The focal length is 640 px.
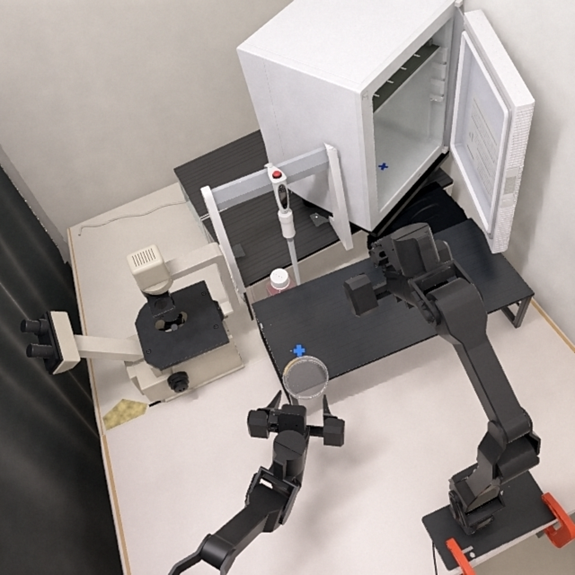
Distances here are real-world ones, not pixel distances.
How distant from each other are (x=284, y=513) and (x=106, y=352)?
51.4cm

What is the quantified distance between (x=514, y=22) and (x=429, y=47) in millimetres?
213

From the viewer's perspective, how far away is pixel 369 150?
1259mm

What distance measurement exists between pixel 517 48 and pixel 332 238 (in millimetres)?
556

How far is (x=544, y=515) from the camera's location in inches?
49.34

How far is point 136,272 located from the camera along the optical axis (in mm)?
1155

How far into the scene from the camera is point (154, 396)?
1.432m

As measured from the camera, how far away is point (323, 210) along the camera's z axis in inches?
60.74

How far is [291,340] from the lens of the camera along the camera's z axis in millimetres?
1358

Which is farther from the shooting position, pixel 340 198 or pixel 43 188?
pixel 43 188

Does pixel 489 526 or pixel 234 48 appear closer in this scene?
pixel 489 526

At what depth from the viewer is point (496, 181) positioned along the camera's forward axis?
3.976ft

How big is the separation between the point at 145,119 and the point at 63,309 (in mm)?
590

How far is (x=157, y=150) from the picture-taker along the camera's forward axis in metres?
1.729

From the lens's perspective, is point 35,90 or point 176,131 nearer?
point 35,90

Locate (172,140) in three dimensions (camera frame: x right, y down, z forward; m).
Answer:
(-0.311, -0.399, 1.726)

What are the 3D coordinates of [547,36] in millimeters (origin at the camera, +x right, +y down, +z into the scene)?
(448, -433, 1096)
